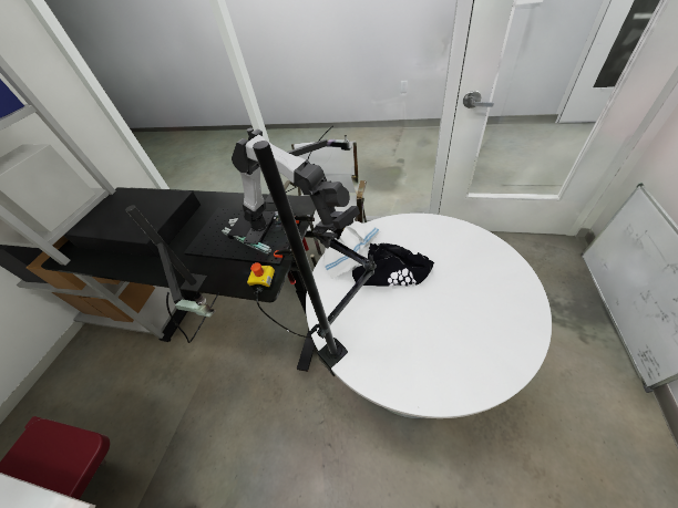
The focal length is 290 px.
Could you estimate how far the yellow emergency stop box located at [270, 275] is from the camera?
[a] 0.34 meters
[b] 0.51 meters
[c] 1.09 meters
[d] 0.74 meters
[c] 1.09 meters

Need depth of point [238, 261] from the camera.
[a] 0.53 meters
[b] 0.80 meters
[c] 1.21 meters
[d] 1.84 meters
[c] 1.21 meters

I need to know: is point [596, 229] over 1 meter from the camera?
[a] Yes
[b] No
[a] Yes

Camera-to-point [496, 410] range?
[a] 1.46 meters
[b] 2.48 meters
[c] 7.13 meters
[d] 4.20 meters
[a] 1.46 meters

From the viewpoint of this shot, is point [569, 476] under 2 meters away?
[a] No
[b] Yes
[b] Yes

